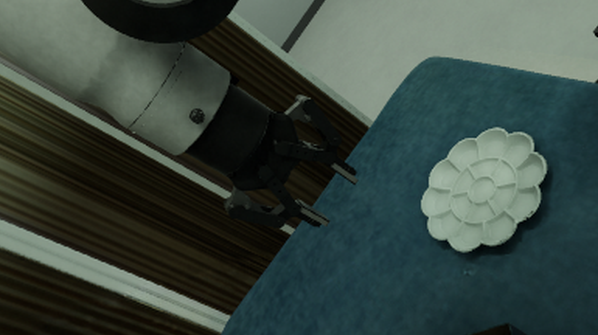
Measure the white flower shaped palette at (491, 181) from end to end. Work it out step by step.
Physical size: about 17.6 cm
Endpoints: (435, 238), (532, 141)
Apparent size = sqrt((532 - 435)^2 + (238 - 141)^2) = 137 px
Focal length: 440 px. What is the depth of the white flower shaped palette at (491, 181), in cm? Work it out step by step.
Distance = focal length * physical size / apparent size = 440 * 17.6 / 137 = 56.5 cm
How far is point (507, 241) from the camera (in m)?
0.522
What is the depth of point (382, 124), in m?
0.848
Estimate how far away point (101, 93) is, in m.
0.329
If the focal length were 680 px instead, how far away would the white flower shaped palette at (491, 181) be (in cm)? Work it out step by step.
Distance = focal length * physical size / apparent size = 680 * 17.6 / 137 = 87.4 cm
